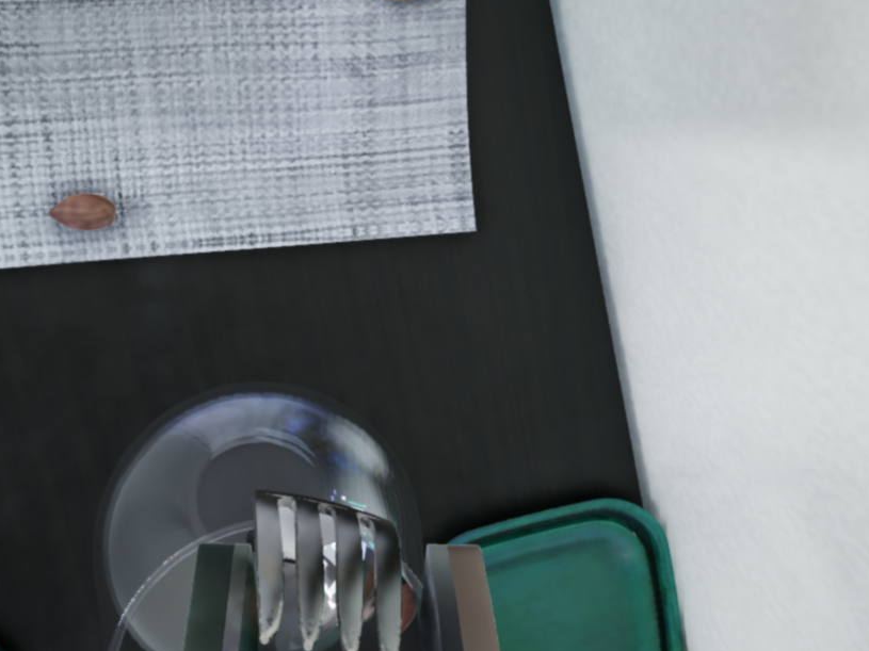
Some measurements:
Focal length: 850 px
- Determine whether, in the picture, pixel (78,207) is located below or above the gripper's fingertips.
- Above
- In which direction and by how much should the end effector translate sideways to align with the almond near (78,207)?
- Left 0.076 meters
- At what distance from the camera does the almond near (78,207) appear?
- 0.247 meters
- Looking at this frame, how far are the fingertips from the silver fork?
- 0.031 meters
